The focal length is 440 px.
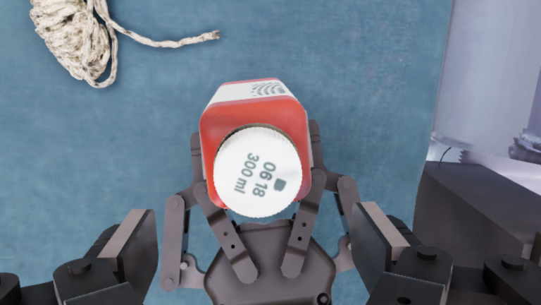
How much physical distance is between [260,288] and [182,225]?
0.205ft

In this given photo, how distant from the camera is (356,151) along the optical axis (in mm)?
433

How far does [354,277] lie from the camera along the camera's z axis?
46.6 centimetres

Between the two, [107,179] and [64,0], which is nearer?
[64,0]

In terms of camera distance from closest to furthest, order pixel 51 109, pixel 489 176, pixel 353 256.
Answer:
pixel 353 256 → pixel 51 109 → pixel 489 176

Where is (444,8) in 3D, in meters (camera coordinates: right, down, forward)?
(0.160, -0.132, 0.404)

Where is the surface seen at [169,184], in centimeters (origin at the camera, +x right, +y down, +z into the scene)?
(-9.9, 3.1, 43.1)

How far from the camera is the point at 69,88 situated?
0.40 m

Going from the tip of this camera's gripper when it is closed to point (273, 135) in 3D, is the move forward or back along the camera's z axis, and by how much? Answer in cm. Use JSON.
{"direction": "forward", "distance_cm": 4.4}

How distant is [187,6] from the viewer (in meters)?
0.39

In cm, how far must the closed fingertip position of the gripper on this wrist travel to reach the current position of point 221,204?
8.6

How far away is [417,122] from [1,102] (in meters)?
0.39

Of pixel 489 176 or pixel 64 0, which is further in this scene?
pixel 489 176

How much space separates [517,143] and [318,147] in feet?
1.36

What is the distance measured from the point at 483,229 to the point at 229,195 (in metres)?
0.46

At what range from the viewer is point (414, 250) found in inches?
4.38

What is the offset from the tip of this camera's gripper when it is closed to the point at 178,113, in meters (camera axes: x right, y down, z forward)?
(-0.081, -0.064, 0.262)

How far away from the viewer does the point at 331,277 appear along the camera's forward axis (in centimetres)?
27.3

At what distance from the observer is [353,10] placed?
400mm

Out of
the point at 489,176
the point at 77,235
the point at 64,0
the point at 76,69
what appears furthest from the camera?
the point at 489,176

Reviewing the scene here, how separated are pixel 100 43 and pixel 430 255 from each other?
0.34 m

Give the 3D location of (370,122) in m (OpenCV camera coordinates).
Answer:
(0.097, -0.029, 0.426)

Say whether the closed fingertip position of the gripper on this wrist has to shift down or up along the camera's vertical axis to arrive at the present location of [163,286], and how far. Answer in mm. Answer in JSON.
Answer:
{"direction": "down", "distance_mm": 55}

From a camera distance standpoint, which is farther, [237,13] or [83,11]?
[237,13]

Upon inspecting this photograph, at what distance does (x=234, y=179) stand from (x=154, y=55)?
0.799 ft

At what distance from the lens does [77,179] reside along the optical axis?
42.5cm

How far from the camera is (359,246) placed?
0.470 ft
